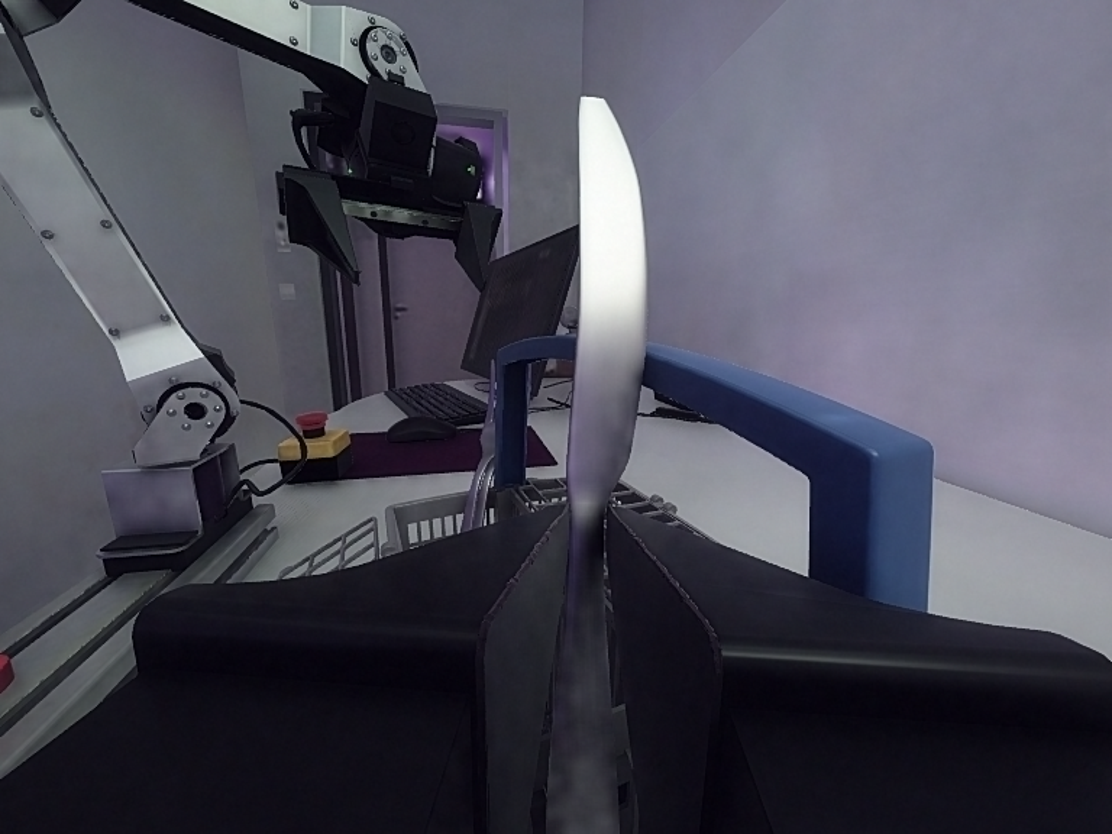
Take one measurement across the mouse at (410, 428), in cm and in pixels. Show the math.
Real size ≈ 11.7 cm
Opposite edges: (386, 431), (453, 425)
Size in the image = sqrt((453 - 386)^2 + (431 - 425)^2) = 67 px
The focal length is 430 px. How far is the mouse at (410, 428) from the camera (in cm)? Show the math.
Depth = focal length * real size / size in the image = 430 * 11.7 / 67 = 75.1 cm
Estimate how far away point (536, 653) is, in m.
0.06
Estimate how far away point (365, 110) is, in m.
0.32
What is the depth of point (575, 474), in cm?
11.2
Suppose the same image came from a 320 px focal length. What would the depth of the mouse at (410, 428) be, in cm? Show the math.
Depth = focal length * real size / size in the image = 320 * 11.7 / 67 = 55.9 cm
